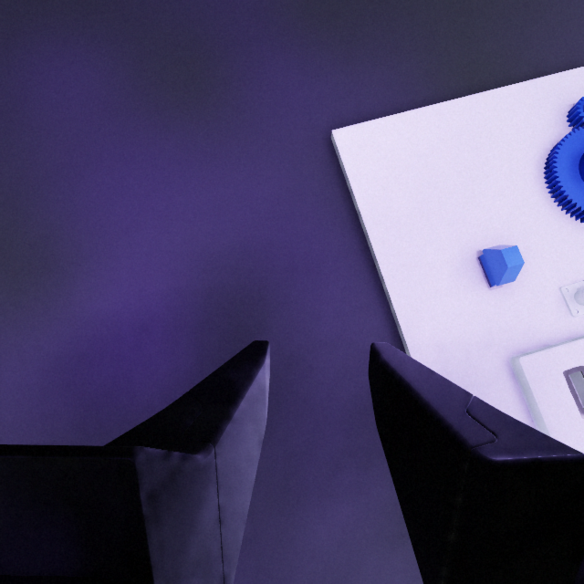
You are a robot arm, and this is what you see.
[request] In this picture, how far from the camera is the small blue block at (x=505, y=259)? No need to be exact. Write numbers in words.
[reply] twenty-one centimetres
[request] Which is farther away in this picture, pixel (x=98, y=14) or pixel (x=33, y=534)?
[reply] pixel (x=98, y=14)
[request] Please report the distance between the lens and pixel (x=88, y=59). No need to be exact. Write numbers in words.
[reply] twenty-eight centimetres
